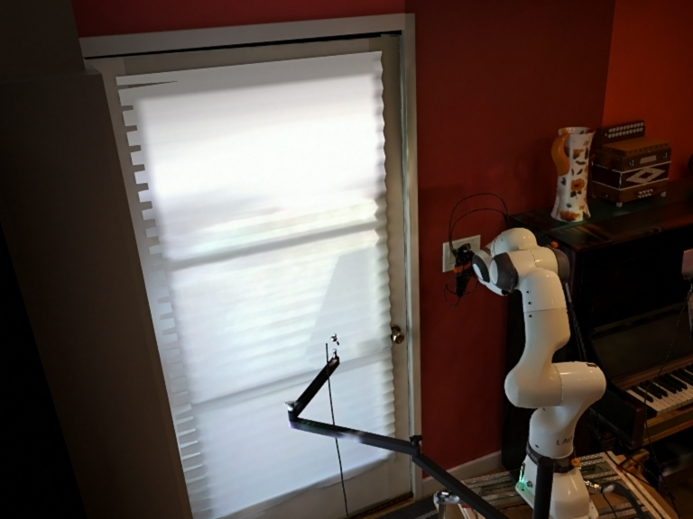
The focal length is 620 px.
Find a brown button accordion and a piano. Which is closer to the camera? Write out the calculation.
Brown button accordion: at (626, 150), depth ≈ 238.2 cm
Piano: at (585, 241), depth ≈ 216.4 cm
Comparison: 216.4 < 238.2
Closer: piano
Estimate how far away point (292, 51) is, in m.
1.924
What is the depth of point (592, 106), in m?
2.468
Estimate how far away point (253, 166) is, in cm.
199.3
